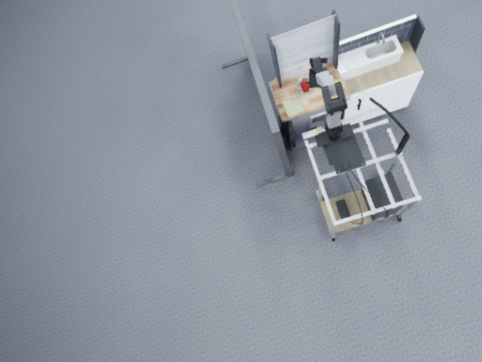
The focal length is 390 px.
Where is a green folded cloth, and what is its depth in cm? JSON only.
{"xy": [293, 107], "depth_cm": 223.3}
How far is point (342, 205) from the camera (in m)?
2.519
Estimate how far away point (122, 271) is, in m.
2.830
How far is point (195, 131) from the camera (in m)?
3.006
